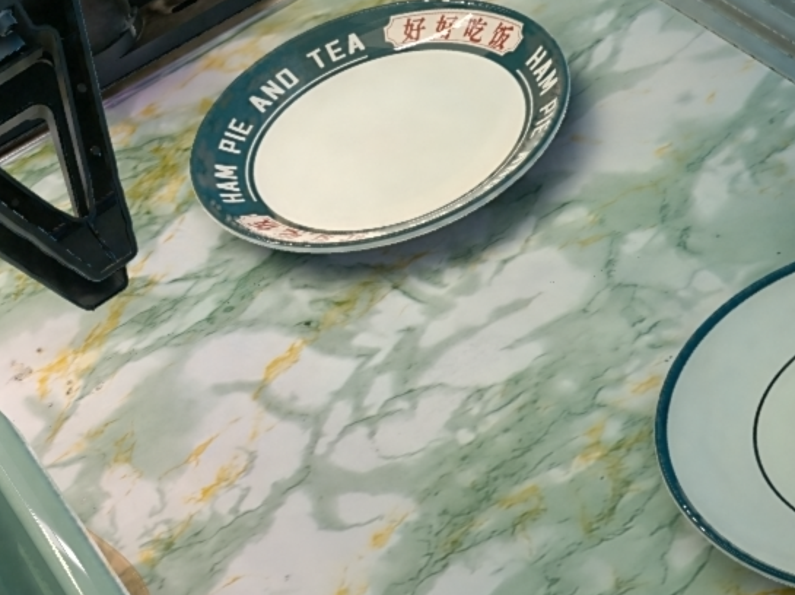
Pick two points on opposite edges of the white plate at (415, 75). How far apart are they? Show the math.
Real size ≈ 18.2 cm
Edge pixels: (192, 188), (567, 63)
Apparent size = √((567 − 192)² + (188 − 63)²) = 395 px
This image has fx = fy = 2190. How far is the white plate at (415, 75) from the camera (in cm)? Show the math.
Distance = focal length × real size / apparent size = 2190 × 18.2 / 395 = 100.9 cm
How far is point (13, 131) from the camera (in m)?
1.127
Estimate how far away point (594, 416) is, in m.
0.858
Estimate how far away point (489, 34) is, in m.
1.048
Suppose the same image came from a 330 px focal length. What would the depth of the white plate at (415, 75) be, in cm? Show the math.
Distance = focal length × real size / apparent size = 330 × 18.2 / 395 = 15.2 cm
